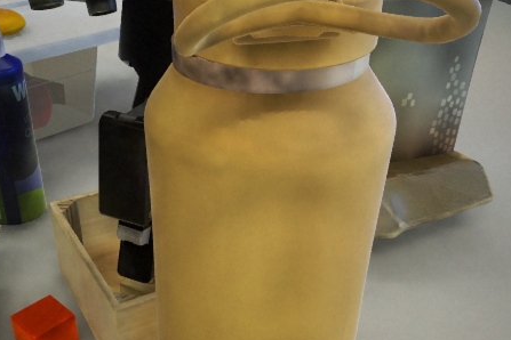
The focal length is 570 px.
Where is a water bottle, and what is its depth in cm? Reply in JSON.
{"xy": [289, 194], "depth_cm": 17.6}
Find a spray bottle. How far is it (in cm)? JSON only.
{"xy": [6, 147], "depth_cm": 45.5}
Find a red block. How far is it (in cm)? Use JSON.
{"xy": [44, 325], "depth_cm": 34.3}
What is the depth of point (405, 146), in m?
0.467
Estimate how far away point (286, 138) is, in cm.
17.1
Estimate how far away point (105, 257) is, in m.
0.446
